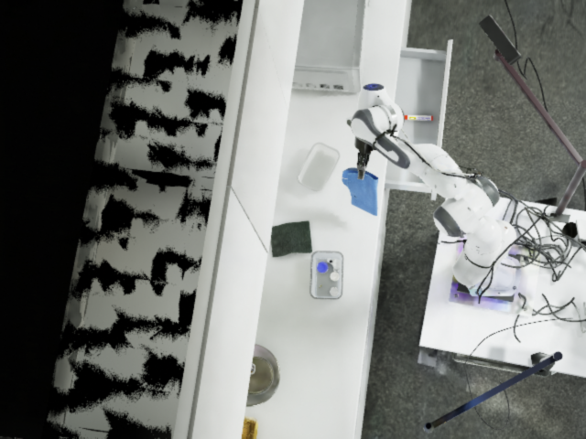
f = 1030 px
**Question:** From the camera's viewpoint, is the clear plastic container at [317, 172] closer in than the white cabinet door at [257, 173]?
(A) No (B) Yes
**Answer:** (A) No

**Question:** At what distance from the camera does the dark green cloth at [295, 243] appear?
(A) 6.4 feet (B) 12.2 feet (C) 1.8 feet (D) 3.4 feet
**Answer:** (B) 12.2 feet

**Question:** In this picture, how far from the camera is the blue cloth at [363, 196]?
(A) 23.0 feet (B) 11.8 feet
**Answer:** (B) 11.8 feet

